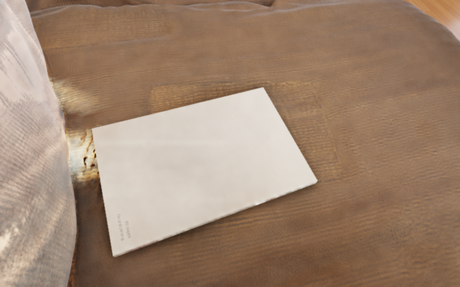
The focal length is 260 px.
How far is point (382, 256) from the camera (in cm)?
22.5
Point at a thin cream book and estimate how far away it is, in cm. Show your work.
Location: (182, 182)
Edge pixels: (102, 193), (285, 126)
Size in the image = sqrt((285 - 102)**2 + (193 - 126)**2) = 195 px
Actual size ~ 18.6 cm
Distance from the camera = focal length * actual size / size in the image = 260 * 18.6 / 195 = 24.8 cm
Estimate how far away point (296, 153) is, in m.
0.258
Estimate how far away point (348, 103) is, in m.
0.300
